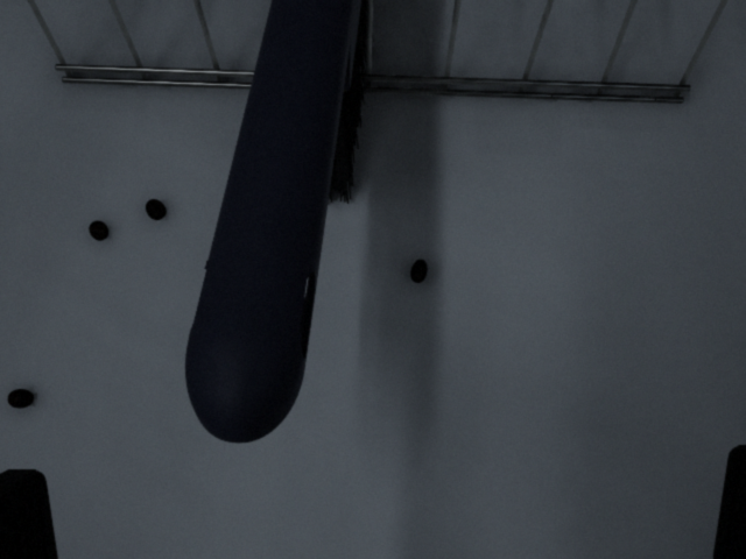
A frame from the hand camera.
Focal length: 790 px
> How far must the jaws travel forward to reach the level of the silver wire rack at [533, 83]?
27.7 centimetres
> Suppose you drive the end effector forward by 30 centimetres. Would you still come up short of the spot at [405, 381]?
No
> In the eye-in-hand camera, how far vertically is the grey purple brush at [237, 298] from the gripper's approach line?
Up 0.5 centimetres
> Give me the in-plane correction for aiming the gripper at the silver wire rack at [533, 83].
Right 7.9 centimetres, then up 4.2 centimetres
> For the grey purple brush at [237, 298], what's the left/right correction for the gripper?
Left 3.4 centimetres
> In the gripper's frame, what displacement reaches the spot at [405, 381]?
Right 1.6 centimetres, then down 7.6 centimetres, then forward 20.4 centimetres
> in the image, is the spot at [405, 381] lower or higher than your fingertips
Higher
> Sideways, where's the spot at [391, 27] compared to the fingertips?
Right 1.4 centimetres
